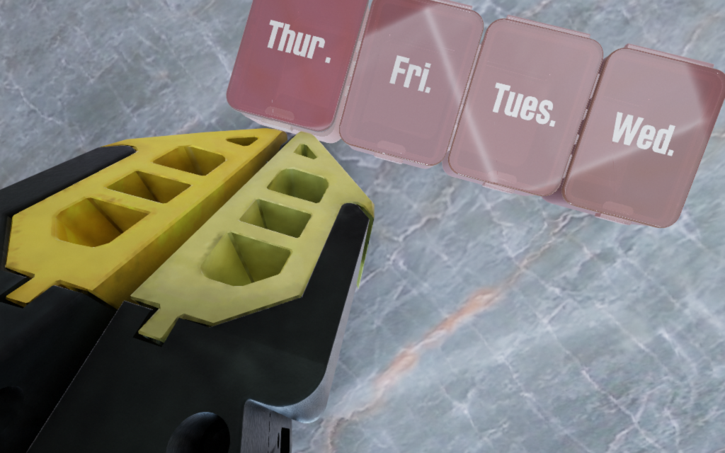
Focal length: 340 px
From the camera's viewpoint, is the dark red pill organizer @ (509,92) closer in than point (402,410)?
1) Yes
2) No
1) Yes
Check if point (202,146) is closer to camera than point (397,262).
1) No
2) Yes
2) Yes
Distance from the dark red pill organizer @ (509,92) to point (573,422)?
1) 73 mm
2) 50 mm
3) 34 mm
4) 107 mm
4) 107 mm
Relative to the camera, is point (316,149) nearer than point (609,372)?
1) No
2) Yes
2) Yes
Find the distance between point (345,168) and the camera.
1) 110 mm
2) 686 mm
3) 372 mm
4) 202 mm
1) 110 mm
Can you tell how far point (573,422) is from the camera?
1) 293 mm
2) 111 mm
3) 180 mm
2) 111 mm
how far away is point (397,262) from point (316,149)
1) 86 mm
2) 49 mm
2) 49 mm
